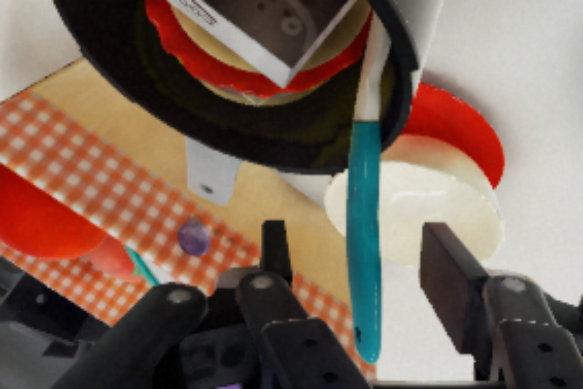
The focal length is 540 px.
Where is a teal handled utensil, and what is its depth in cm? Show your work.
Position in the image: (365, 317)
Opposite edges: (362, 123), (365, 362)
Span in the image = √((365 - 362)² + (362 - 123)²) = 239 px
Real span ≈ 7.0 cm
Distance from the camera = focal length · real span / span in the image = 540 · 7.0 / 239 = 15.8 cm
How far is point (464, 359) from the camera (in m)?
0.430
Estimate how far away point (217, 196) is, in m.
0.263
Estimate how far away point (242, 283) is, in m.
0.122
